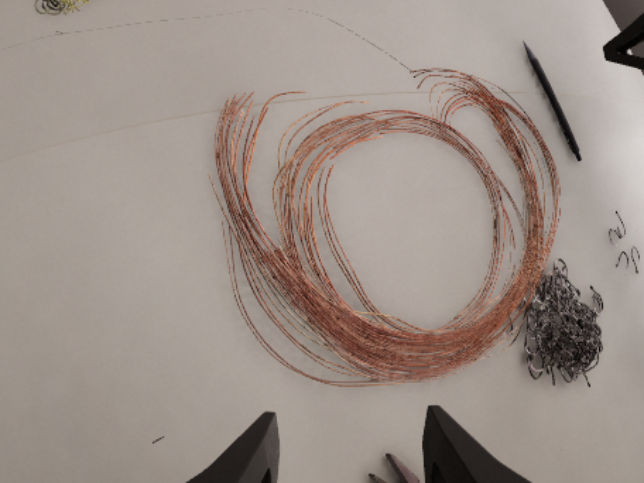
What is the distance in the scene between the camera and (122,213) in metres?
0.200

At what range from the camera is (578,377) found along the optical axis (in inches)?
12.19

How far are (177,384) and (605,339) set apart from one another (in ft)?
1.194

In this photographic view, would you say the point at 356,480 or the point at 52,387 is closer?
the point at 52,387

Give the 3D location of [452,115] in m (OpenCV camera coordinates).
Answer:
(0.098, -0.099, 0.318)

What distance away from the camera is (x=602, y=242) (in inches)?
14.74

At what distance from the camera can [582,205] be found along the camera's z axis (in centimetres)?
37.2

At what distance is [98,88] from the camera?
0.686ft

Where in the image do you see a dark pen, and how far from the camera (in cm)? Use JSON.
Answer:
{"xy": [572, 143], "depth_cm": 38.2}

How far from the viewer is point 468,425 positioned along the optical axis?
250 mm

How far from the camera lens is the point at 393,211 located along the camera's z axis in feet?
0.879

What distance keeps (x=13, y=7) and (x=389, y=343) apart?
1.004 feet

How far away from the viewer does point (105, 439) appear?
16.8 centimetres

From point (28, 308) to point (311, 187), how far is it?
0.531 feet

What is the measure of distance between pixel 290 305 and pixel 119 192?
103 mm

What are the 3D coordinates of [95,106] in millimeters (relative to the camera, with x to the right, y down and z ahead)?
(-121, -73, 206)

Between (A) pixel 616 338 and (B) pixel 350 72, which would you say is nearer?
(B) pixel 350 72

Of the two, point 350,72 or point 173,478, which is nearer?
point 173,478
